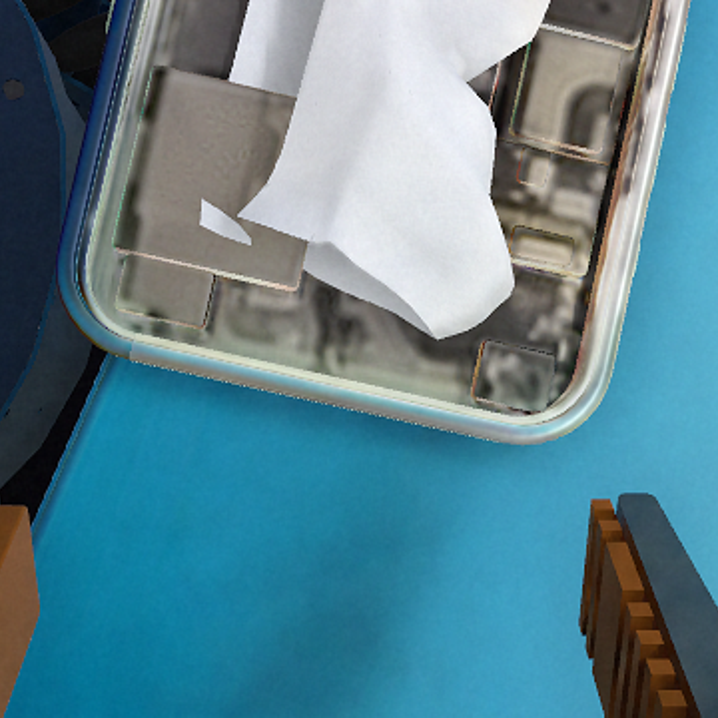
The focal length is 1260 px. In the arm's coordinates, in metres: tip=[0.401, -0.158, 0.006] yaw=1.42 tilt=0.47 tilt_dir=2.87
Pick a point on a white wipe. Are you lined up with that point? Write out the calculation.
White wipe: pixel (407, 66)
Spot straight below the gripper: (298, 526)
Error right in the image ~ 0.012 m
Error up in the image ~ 0.057 m
Image right, in the arm's axes = (cos(yaw), sin(yaw)) = (cos(1.42), sin(1.42)) = (0.150, 0.989)
Image up, in the arm's axes = (-sin(yaw), cos(yaw)) = (-0.989, 0.150)
Move = error right * image right + error up * image up = 0.012 * (0.150, 0.989) + 0.057 * (-0.989, 0.150) = (-0.055, 0.020) m
Target = tip + move = (0.401, -0.158) + (-0.055, 0.020) = (0.346, -0.138) m
Distance to move = sqrt((-0.055)**2 + 0.020**2) = 0.059 m
Lined up (within 0.02 m)? 0.059 >= 0.02, so no
